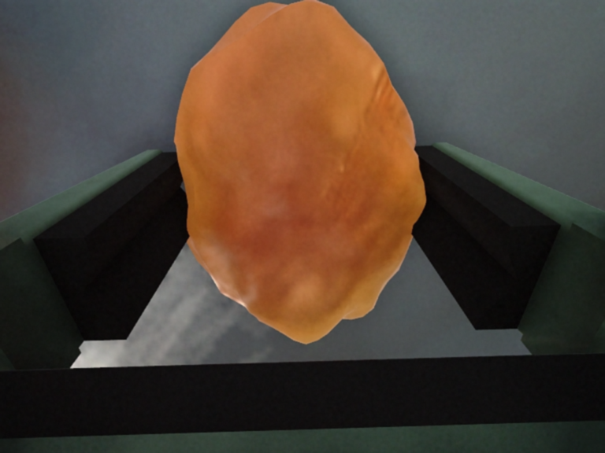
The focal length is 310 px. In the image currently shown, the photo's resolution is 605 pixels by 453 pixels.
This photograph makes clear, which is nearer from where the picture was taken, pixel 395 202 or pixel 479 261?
pixel 479 261

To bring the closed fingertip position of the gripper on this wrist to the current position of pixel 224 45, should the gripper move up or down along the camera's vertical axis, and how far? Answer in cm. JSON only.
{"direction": "up", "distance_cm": 2.4}

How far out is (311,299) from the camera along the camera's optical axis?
0.089 m

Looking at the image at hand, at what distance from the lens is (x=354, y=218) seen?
0.265 feet

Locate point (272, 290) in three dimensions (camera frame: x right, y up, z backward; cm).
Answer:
(-0.8, -1.8, -8.7)

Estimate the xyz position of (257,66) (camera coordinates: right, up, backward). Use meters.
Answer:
(-0.010, 0.035, -0.067)

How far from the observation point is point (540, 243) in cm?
4.7

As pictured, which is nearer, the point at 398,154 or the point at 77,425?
the point at 77,425

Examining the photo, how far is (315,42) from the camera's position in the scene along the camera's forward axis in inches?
2.53

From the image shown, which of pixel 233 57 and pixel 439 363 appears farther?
pixel 233 57

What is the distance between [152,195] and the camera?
66 millimetres

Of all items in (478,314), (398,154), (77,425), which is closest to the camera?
(77,425)

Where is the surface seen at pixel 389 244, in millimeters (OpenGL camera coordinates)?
(24, -5, -85)

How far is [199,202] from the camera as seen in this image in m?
0.080

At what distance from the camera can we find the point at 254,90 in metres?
0.069

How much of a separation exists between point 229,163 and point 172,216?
0.077ft

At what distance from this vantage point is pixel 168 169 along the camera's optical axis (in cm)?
7.5

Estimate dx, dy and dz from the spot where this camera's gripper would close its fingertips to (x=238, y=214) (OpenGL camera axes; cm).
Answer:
(-1.5, -1.4, 2.2)

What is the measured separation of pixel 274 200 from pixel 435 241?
0.040 metres

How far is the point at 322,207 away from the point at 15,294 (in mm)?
57

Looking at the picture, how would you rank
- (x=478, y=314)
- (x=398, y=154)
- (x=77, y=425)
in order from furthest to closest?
(x=398, y=154)
(x=478, y=314)
(x=77, y=425)

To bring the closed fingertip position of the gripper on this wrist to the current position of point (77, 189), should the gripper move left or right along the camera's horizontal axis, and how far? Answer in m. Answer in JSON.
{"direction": "left", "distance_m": 0.043}

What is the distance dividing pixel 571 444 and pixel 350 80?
0.217ft

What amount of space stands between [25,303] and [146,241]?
2.7 cm

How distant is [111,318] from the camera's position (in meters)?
0.053

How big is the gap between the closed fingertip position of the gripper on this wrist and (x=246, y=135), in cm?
3.3

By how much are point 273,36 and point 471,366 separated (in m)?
0.068
